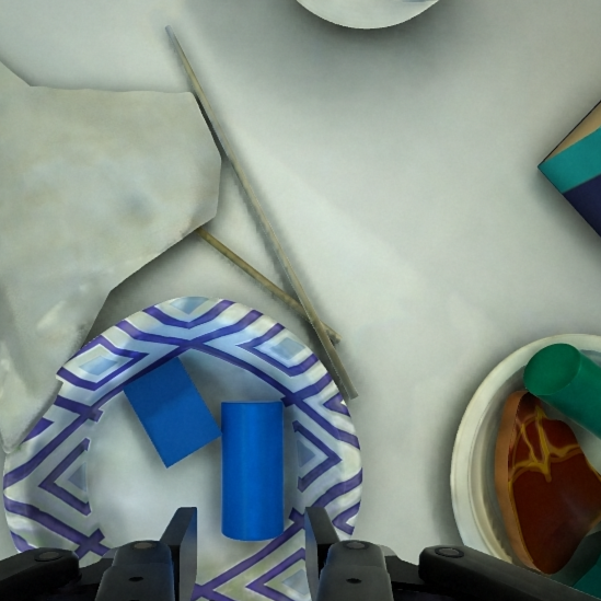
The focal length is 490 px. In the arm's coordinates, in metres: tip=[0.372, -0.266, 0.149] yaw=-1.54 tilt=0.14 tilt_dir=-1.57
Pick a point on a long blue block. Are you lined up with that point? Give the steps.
Long blue block: pixel (256, 429)
Where the gripper would land: (232, 493)
Error right in the image ≈ 0.011 m
Error up in the image ≈ 0.028 m
Image right, in the arm's axes = (cos(yaw), sin(yaw)) = (cos(-1.54), sin(-1.54)) = (0.031, -1.000)
Image up, in the arm's axes = (-sin(yaw), cos(yaw)) = (1.000, 0.031)
Move = error right × image right + error up × image up = 0.011 × (0.031, -1.000) + 0.028 × (1.000, 0.031) = (0.028, -0.010) m
New position = tip + move = (0.372, -0.266) + (0.028, -0.010) = (0.400, -0.276) m
Distance to move = √(0.028² + (-0.010)²) = 0.030 m
Lined up (within 0.02 m)? 0.030 ≥ 0.02, so no
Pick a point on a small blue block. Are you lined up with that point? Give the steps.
Small blue block: pixel (150, 394)
Where the gripper would land: (232, 493)
Error right in the image ≈ -0.037 m
Error up in the image ≈ 0.043 m
Image right, in the arm's axes = (cos(yaw), sin(yaw)) = (cos(-1.54), sin(-1.54)) = (0.031, -1.000)
Image up, in the arm's axes = (-sin(yaw), cos(yaw)) = (1.000, 0.031)
Move = error right × image right + error up × image up = -0.037 × (0.031, -1.000) + 0.043 × (1.000, 0.031) = (0.042, 0.038) m
New position = tip + move = (0.372, -0.266) + (0.042, 0.038) = (0.414, -0.228) m
Distance to move = √(0.042² + 0.038²) = 0.057 m
Lined up (within 0.02 m)? 0.057 ≥ 0.02, so no
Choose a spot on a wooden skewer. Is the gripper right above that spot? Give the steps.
Wooden skewer: pixel (253, 275)
Where the gripper would land: (232, 493)
Error right in the image ≈ 0.013 m
Error up in the image ≈ 0.103 m
Image right, in the arm's axes = (cos(yaw), sin(yaw)) = (cos(-1.54), sin(-1.54)) = (0.031, -1.000)
Image up, in the arm's axes = (-sin(yaw), cos(yaw)) = (1.000, 0.031)
Move = error right × image right + error up × image up = 0.013 × (0.031, -1.000) + 0.103 × (1.000, 0.031) = (0.103, -0.010) m
New position = tip + move = (0.372, -0.266) + (0.103, -0.010) = (0.475, -0.276) m
Distance to move = √(0.103² + (-0.010)²) = 0.103 m
Lined up (within 0.02 m)? 0.103 ≥ 0.02, so no
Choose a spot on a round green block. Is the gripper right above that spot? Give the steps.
Round green block: pixel (568, 376)
Where the gripper would land: (232, 493)
Error right in the image ≈ 0.158 m
Error up in the image ≈ 0.051 m
Image right, in the arm's axes = (cos(yaw), sin(yaw)) = (cos(-1.54), sin(-1.54)) = (0.031, -1.000)
Image up, in the arm's axes = (-sin(yaw), cos(yaw)) = (1.000, 0.031)
Move = error right × image right + error up × image up = 0.158 × (0.031, -1.000) + 0.051 × (1.000, 0.031) = (0.056, -0.156) m
New position = tip + move = (0.372, -0.266) + (0.056, -0.156) = (0.428, -0.422) m
Distance to move = √(0.056² + (-0.156)²) = 0.166 m
Lined up (within 0.02 m)? 0.166 ≥ 0.02, so no
